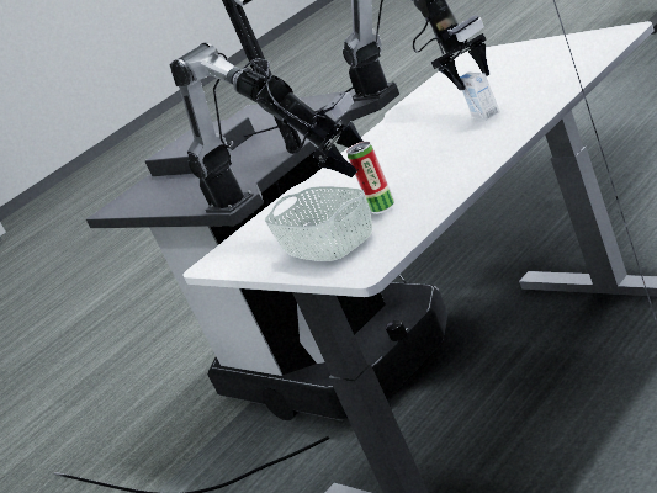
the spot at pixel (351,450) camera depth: 2.77 m.
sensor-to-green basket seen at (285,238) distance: 2.05 m.
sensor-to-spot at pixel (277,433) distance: 2.99 m.
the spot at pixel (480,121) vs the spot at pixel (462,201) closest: The spot at pixel (462,201).
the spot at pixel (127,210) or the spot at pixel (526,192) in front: The spot at pixel (127,210).
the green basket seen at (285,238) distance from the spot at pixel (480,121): 0.62 m.
